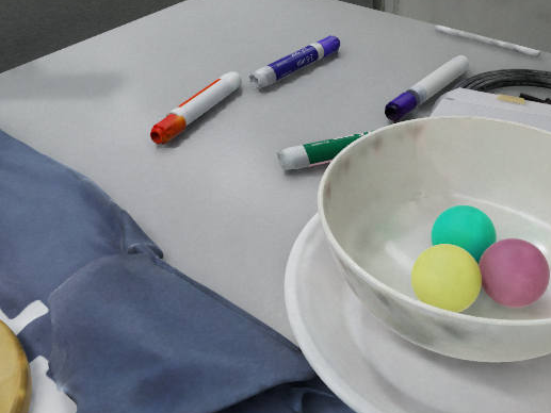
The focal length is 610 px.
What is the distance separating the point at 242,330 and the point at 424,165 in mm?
164

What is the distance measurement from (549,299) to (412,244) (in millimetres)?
88

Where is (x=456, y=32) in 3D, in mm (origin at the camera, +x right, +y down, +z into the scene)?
(208, -199, 673)

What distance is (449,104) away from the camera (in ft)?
1.624

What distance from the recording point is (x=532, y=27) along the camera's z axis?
118.3 centimetres

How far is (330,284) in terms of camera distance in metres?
0.376

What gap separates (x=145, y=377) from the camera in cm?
31.6

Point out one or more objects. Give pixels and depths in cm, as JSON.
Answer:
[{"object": "white marker", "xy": [456, 66], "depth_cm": 58.2}, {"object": "pink ball", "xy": [508, 264], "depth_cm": 32.5}, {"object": "yellow ball", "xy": [451, 277], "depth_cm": 32.4}, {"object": "purple marker", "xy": [258, 77], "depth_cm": 58.9}]

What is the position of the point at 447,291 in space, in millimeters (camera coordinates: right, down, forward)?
(93, 45, 324)

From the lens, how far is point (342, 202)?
37.0 centimetres

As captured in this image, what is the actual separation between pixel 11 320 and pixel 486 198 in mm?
310

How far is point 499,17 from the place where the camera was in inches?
47.99

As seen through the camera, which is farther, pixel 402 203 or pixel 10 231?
pixel 10 231

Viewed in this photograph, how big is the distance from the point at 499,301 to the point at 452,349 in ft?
0.212

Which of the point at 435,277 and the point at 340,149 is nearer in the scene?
the point at 435,277

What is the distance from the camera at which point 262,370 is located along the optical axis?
315 mm

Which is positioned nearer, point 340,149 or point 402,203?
point 402,203

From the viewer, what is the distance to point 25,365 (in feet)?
1.128
